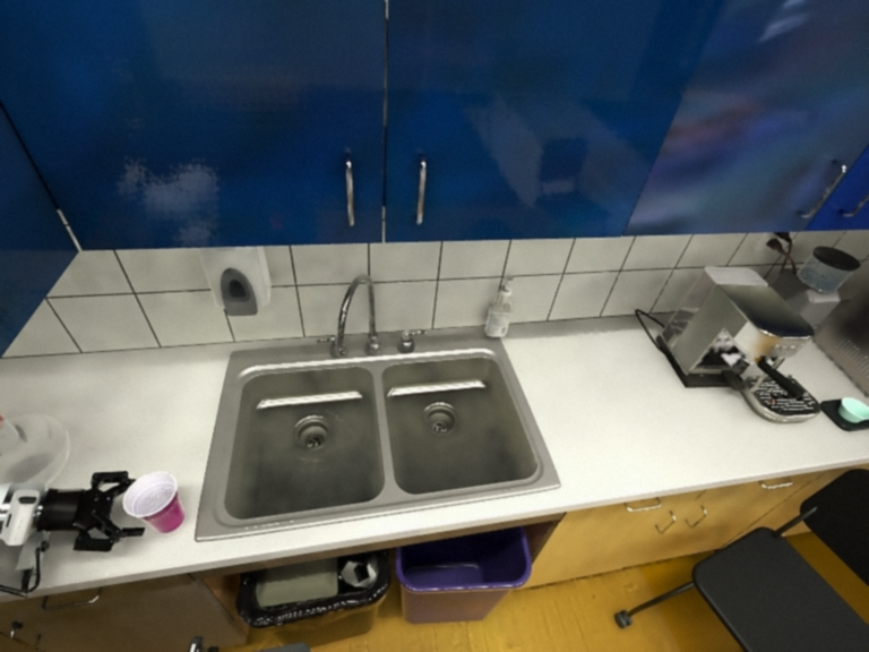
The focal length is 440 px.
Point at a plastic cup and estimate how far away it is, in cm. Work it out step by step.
Location: (155, 488)
Edges: (132, 483), (184, 515)
Size in pixels = √((184 - 132)² + (515 - 483)²) = 61 px
Physical size ≈ 12.5 cm
Distance = focal length · physical size / size in pixels = 440 · 12.5 / 61 = 90.2 cm
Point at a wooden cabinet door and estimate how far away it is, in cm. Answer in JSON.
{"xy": [680, 538], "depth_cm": 154.2}
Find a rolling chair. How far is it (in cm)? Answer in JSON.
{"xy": [750, 602], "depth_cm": 127.9}
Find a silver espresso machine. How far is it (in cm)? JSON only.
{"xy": [771, 324], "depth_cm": 111.1}
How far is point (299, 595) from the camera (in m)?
1.198
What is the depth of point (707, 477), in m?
1.117
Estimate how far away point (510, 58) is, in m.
0.588
